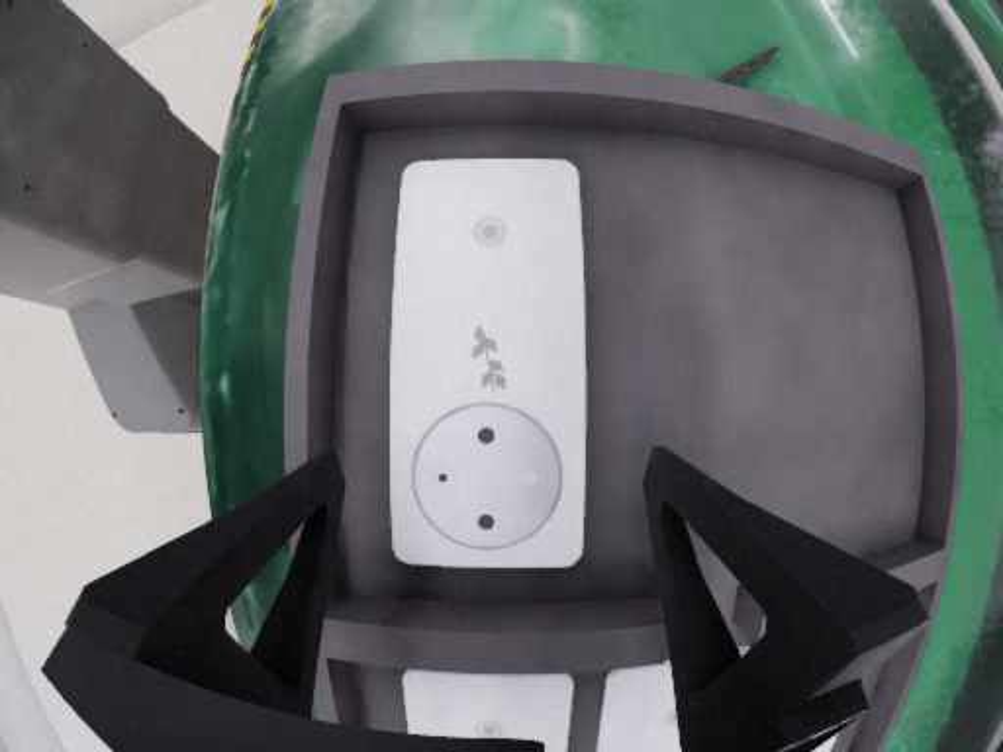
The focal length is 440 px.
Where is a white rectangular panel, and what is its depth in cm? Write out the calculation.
Position in the image: (453, 392)
Endpoints: (390, 363), (585, 363)
Size in the image = 585 - 390 = 195 px
Real size: about 7.1 cm
Depth = focal length * real size / size in the image = 440 * 7.1 / 195 = 16.0 cm
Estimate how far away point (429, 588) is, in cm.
15.4
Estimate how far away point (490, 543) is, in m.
0.150
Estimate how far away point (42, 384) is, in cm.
92.5
